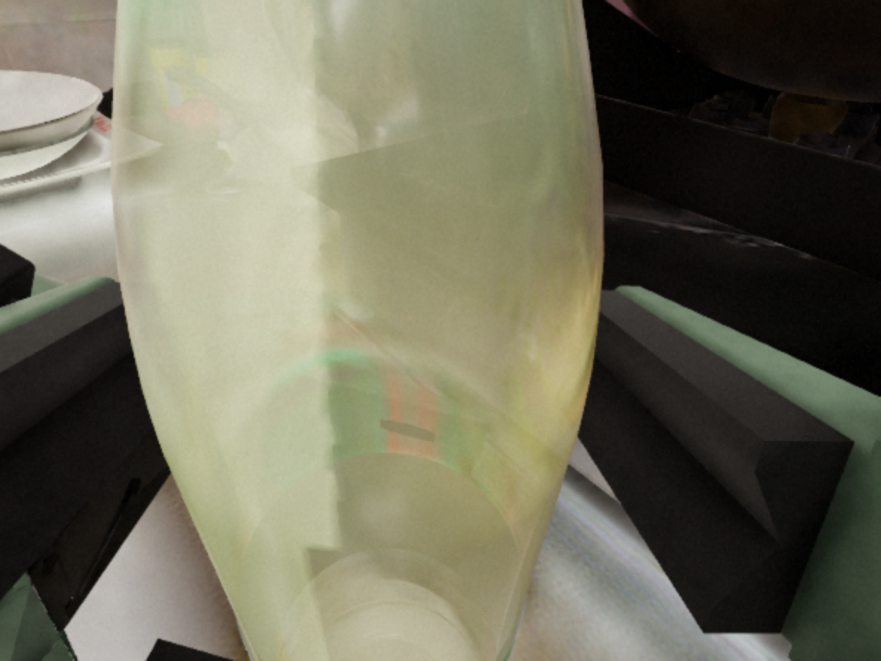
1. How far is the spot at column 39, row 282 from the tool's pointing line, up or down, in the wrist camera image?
up by 0.1 cm
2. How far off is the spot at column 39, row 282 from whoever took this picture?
13.0 cm
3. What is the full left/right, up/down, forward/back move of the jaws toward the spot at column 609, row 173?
right by 12.9 cm, up by 1.9 cm and forward by 22.2 cm
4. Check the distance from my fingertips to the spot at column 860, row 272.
24.4 cm
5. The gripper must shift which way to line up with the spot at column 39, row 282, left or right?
left
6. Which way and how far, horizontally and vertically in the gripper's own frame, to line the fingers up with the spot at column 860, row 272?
right by 20.9 cm and down by 1.8 cm
